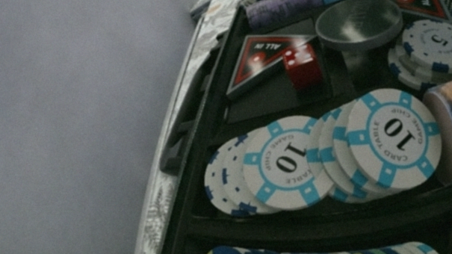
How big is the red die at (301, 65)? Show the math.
True size ≈ 2.2 cm
Endpoints: (294, 47), (310, 86)
Size in the image = √((310 - 294)² + (86 - 47)²) = 42 px
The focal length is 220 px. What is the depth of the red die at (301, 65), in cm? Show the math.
Distance from the camera = focal length · true size / size in the image = 220 · 2.2 / 42 = 11.5 cm
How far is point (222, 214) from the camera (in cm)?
11.1
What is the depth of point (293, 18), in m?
0.176
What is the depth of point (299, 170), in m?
0.076
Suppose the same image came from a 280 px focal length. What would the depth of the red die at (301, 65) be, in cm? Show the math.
Distance from the camera = focal length · true size / size in the image = 280 · 2.2 / 42 = 14.7 cm
